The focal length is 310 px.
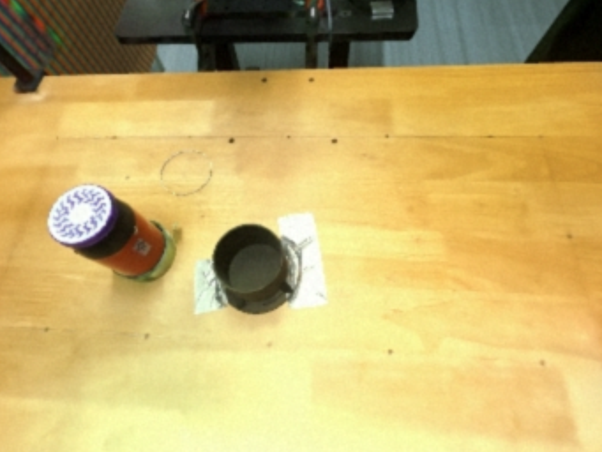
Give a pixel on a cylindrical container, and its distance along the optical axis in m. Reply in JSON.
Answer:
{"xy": [127, 235], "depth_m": 0.315}

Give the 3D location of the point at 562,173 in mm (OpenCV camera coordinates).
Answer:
(347, -69, 438)

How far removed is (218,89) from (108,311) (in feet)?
1.271

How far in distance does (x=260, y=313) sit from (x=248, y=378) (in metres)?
0.074

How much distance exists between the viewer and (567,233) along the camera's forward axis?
0.404 metres

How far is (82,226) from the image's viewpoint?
28.7 cm

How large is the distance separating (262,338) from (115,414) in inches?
7.27

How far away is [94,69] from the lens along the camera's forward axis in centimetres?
120.2

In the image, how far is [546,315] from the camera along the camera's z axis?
1.199 ft

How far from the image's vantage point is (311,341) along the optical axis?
14.21 inches

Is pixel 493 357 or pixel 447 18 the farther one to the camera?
pixel 447 18

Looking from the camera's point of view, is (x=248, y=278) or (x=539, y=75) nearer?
(x=248, y=278)

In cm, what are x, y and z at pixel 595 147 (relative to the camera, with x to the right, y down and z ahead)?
(40.2, -10.7, 45.3)

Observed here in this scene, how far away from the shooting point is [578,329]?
0.358 m

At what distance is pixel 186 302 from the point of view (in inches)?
15.11

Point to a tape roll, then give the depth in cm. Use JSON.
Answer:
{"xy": [154, 274], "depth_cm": 38.3}

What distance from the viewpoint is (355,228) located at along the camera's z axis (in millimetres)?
417

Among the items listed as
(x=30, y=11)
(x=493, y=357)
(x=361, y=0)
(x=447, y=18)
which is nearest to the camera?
(x=493, y=357)

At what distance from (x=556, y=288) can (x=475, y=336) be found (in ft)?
0.377
